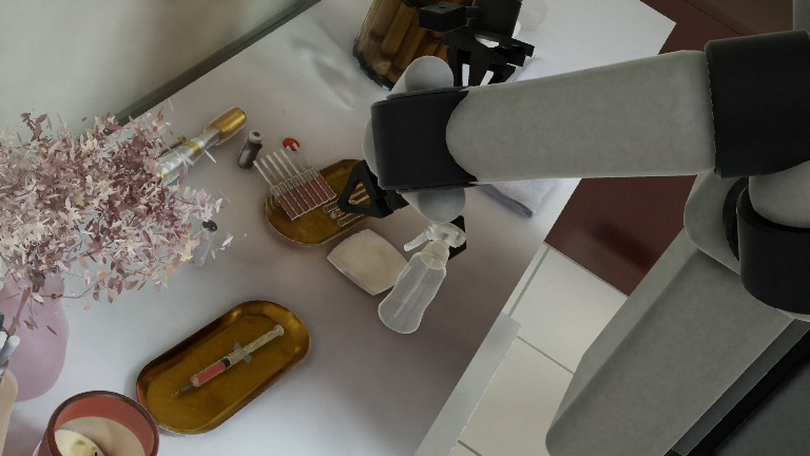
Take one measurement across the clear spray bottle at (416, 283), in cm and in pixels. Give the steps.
Actual size ≈ 4.3 cm
Opposite edges: (399, 275), (435, 294)
Size in pixels = √((435 - 399)² + (294 - 275)²) = 41 px
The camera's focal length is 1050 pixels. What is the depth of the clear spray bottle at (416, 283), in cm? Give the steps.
Distance from the camera = focal length · actual size / size in pixels = 1050 · 4.3 / 41 = 110.1 cm
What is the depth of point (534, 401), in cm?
243.5
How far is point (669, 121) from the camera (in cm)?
63.7
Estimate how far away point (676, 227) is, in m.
2.726
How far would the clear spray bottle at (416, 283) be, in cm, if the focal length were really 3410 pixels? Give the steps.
Distance from the camera = focal length · actual size / size in pixels = 3410 · 4.3 / 41 = 357.6 cm
